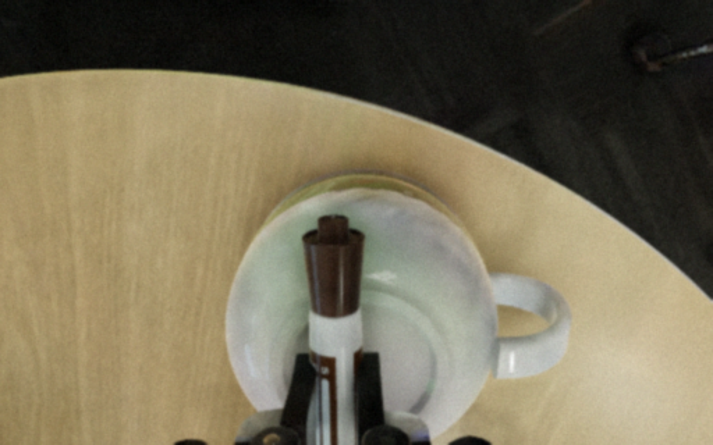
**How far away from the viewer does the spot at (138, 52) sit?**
Approximately 915 mm.

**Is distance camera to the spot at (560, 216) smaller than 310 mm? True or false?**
True.

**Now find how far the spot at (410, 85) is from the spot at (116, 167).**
Approximately 754 mm.

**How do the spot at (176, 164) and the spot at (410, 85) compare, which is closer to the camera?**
The spot at (176, 164).

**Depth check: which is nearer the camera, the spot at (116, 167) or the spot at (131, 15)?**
The spot at (116, 167).

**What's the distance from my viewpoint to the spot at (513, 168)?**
Approximately 242 mm.

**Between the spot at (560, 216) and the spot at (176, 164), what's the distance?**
Approximately 200 mm.

